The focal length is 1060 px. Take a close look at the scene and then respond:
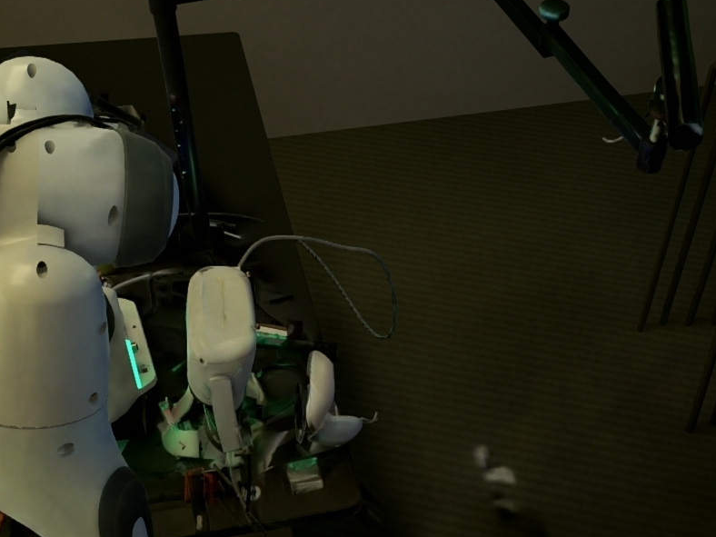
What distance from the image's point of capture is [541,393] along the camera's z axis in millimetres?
2454

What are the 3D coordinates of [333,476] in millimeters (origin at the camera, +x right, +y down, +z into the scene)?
(-31, 257, 1314)

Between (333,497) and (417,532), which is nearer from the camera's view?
(333,497)

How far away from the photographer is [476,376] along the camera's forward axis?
8.180 ft

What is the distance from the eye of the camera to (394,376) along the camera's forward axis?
2.50 meters

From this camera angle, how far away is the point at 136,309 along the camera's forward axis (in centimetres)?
143.2

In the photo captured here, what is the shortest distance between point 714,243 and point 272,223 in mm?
1180

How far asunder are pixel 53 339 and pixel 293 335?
763 mm

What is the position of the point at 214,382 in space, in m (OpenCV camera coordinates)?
(-0.160, 0.128, 1.181)

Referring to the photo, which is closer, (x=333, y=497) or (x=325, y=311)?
(x=333, y=497)

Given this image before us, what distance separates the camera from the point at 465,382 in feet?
8.14

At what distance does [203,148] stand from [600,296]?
126.5cm

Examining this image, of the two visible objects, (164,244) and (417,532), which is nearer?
(164,244)

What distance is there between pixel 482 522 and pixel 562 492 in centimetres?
19.0

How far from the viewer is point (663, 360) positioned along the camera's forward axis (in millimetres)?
2520

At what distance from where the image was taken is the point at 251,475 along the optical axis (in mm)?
1297

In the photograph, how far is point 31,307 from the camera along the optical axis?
0.70 metres
